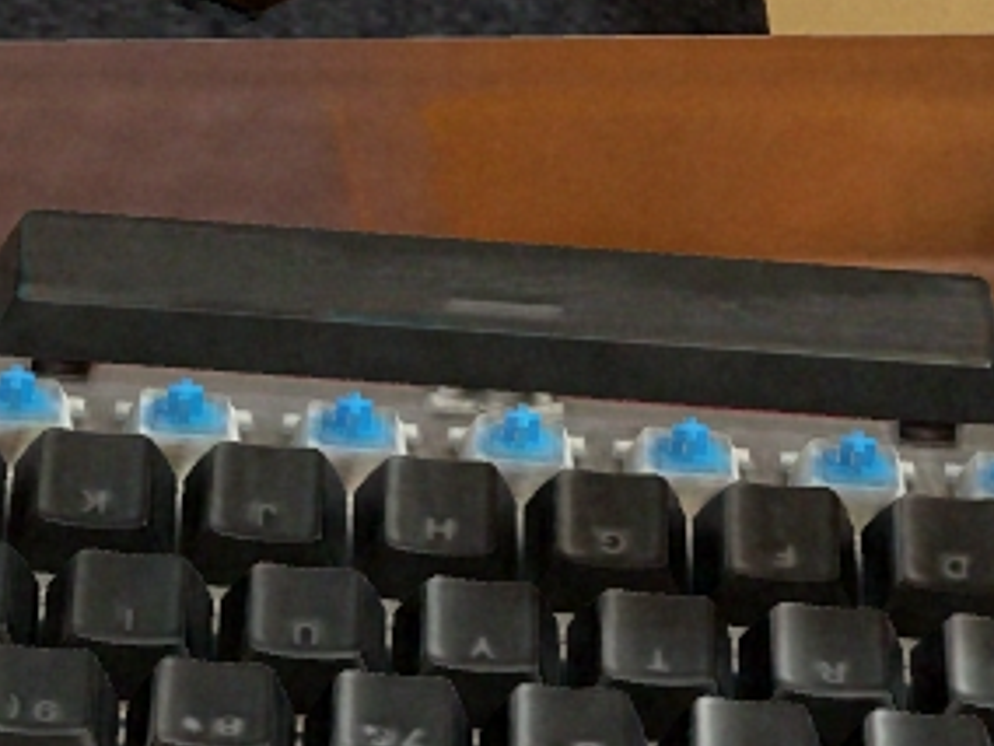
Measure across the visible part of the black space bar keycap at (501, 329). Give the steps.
Real span ≈ 1.8 cm
Opposite edges: (497, 391), (508, 242)
Span in the image = sqrt((508 - 497)^2 + (391 - 242)^2) = 149 px
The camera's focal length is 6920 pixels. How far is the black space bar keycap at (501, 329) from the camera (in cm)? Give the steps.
Distance = focal length * real span / span in the image = 6920 * 1.8 / 149 = 83.6 cm
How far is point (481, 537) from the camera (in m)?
0.770
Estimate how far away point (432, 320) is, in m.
0.798
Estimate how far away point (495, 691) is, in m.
0.754
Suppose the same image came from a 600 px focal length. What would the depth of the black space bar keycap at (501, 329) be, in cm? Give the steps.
Distance = focal length * real span / span in the image = 600 * 1.8 / 149 = 7.2 cm
